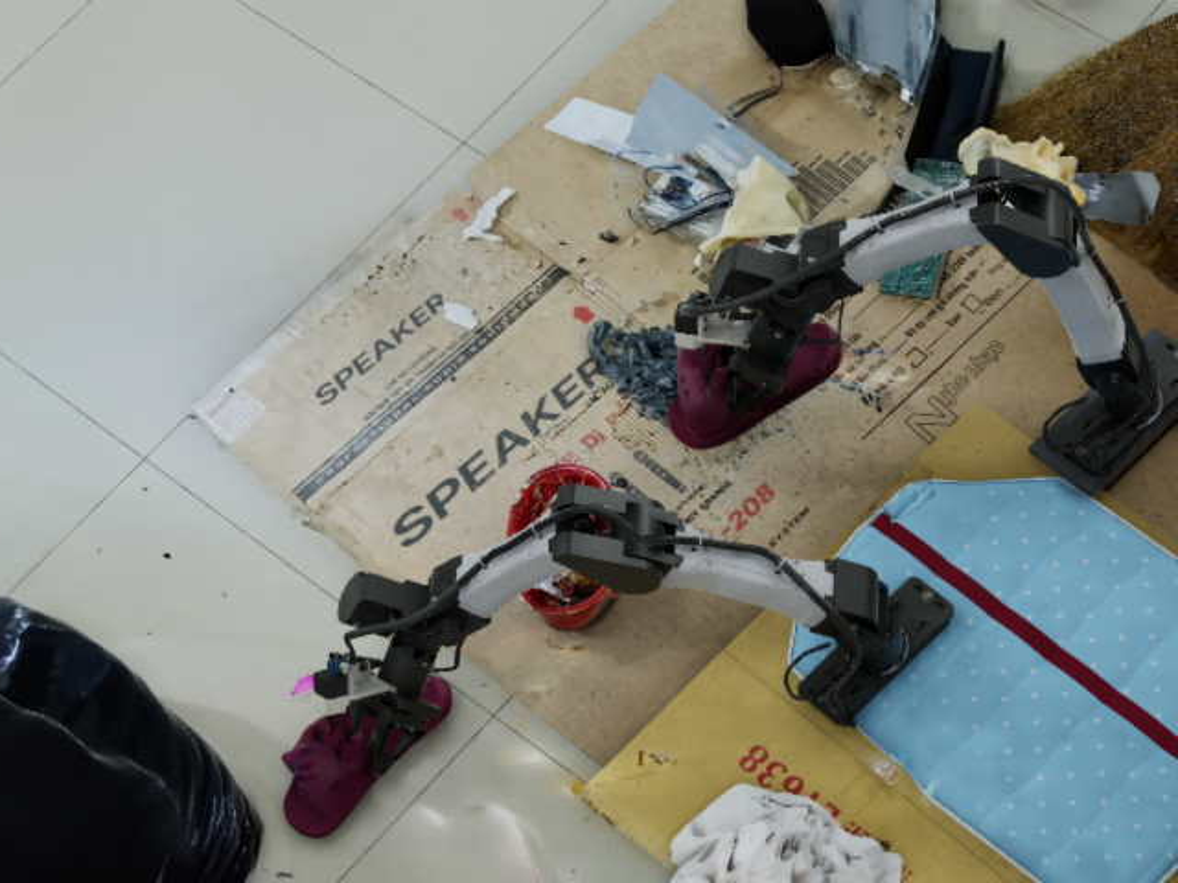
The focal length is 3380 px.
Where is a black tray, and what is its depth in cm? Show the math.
Pixel: (939, 116)
Opposite edges: (923, 95), (991, 116)
Size in the image = √((991 - 923)² + (116 - 95)²) = 71 px
Physical size ≈ 9.4 cm
Depth = focal length × physical size / size in the image = 3380 × 9.4 / 71 = 447.5 cm
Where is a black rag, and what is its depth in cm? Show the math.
Pixel: (779, 30)
Opposite edges: (753, 36), (829, 24)
Size in the image = √((829 - 753)² + (36 - 24)²) = 77 px
Physical size ≈ 10.2 cm
Depth = focal length × physical size / size in the image = 3380 × 10.2 / 77 = 447.7 cm
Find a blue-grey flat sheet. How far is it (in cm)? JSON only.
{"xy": [681, 138], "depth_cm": 429.3}
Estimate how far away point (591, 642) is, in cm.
400.8
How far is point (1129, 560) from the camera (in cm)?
391.3
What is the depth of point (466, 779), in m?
3.948
